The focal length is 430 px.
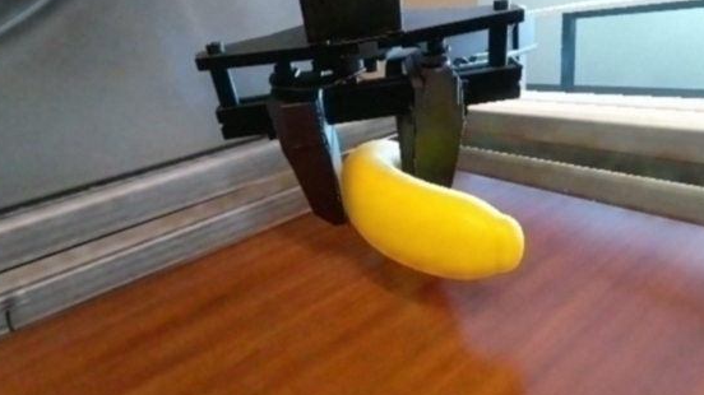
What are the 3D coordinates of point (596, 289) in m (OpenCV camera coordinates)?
(0.074, 0.028, 0.133)

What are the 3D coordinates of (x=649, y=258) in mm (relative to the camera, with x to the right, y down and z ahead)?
(98, 20, 144)

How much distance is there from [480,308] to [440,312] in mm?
12

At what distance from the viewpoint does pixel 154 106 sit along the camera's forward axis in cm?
16.7

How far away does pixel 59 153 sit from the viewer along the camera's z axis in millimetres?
152

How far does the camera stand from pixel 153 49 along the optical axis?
161 mm

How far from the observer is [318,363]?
0.121m

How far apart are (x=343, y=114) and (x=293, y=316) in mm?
67

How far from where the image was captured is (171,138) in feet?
0.569

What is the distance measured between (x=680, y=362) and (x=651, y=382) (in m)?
0.011

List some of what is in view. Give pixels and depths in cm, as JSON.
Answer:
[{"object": "yellow banana", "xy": [435, 219], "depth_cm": 11.2}]

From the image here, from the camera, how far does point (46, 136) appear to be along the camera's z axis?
5.84 inches

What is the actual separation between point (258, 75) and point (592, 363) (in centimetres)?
16.1

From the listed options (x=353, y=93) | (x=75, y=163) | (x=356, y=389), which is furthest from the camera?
(x=75, y=163)

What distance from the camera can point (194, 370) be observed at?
0.410ft

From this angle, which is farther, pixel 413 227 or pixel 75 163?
pixel 75 163

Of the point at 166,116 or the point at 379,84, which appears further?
the point at 166,116

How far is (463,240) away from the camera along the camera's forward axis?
0.109m
